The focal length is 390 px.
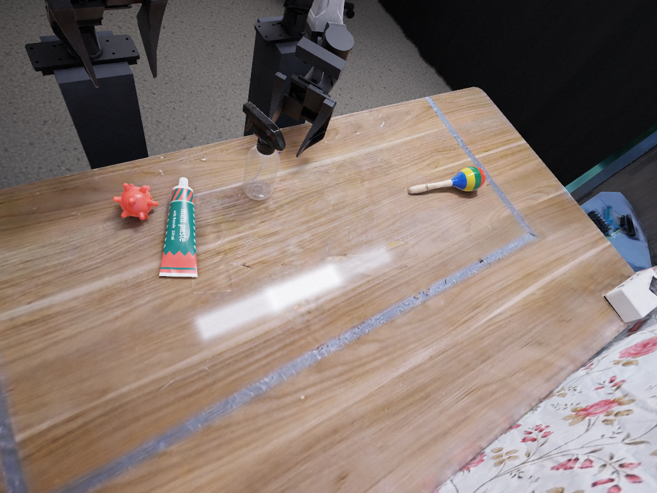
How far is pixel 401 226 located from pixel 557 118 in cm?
178.3

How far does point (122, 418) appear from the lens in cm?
54.3

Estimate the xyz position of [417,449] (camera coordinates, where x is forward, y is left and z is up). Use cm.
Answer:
(63.2, -14.4, -32.8)

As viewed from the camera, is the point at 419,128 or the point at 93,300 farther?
the point at 419,128

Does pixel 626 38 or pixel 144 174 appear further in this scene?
pixel 626 38

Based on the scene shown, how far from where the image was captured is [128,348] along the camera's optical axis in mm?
586

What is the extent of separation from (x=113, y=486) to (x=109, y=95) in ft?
2.471

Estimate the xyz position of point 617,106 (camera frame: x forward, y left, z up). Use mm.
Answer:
(1849, -1370, 664)

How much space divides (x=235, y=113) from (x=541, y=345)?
176.4cm

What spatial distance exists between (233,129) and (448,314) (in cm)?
156.4

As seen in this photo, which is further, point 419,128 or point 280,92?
point 419,128

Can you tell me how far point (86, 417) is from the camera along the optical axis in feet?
1.748

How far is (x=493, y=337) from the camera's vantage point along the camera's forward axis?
769 millimetres

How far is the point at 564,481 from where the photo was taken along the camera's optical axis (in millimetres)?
470

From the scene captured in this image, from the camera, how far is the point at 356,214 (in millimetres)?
819

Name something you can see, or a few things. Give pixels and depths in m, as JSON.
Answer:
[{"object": "red spiky ball", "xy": [132, 198], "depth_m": 0.633}, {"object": "white box", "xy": [629, 294], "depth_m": 0.861}, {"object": "clear spray bottle", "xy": [261, 180], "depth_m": 0.707}, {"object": "multicoloured maraca", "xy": [468, 175], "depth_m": 0.895}]

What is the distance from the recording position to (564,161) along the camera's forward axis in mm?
2148

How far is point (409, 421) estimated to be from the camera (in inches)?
25.56
